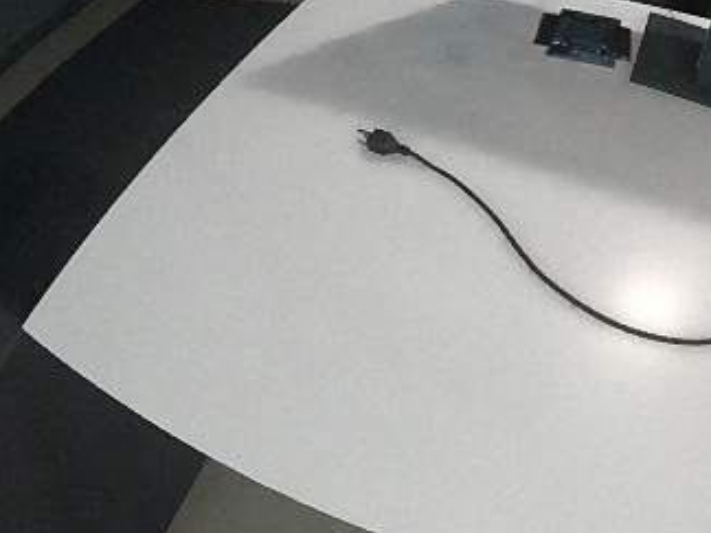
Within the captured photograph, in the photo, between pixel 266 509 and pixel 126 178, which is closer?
pixel 266 509

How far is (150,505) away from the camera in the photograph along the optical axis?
0.958 meters

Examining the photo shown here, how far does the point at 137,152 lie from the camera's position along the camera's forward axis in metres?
1.800

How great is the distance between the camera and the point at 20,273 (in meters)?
1.550

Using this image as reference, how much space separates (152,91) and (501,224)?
1953 millimetres

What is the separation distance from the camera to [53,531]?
0.711 meters

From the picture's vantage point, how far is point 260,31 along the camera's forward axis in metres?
2.162

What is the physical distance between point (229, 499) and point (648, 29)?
4.110ft

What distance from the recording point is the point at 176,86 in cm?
200.6

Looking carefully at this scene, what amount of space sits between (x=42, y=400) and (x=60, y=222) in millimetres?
1217

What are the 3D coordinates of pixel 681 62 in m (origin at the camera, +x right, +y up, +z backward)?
(0.467, 0.279, -0.596)

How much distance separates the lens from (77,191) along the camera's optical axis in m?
1.729

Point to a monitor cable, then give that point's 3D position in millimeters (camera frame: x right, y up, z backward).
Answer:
(376, 137), at (23, 147, -575)

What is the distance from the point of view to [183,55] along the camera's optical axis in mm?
2143

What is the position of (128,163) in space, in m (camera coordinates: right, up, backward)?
(-0.848, 0.347, -1.773)

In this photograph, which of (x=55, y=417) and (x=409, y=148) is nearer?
(x=409, y=148)

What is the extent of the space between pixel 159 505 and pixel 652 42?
1260mm

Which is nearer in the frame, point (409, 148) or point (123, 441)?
point (409, 148)
